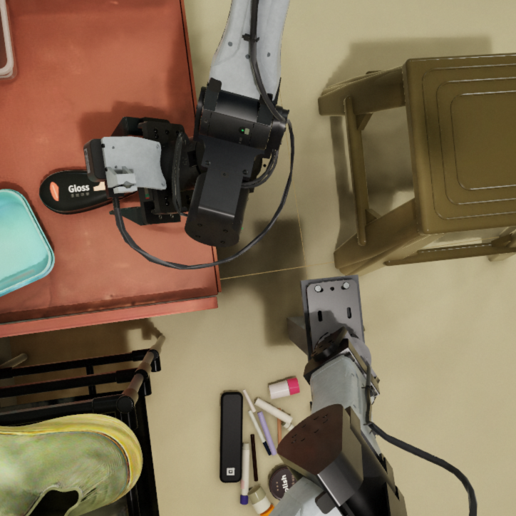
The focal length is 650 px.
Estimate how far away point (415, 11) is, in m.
1.353
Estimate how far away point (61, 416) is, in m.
0.703
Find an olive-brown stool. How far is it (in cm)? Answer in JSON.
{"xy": [511, 164], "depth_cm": 97.8}
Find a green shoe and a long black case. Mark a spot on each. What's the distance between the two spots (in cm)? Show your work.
Green shoe: at (93, 460), depth ≈ 64.2 cm
Long black case: at (232, 437), depth ≈ 128.1 cm
Offset in the image plane ≈ 14.5 cm
Depth offset = 128.1 − 64.2 = 63.9 cm
Straight-line distance = √(offset in the image plane² + depth offset²) = √(14.5² + 63.9²) = 65.5 cm
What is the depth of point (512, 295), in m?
1.397
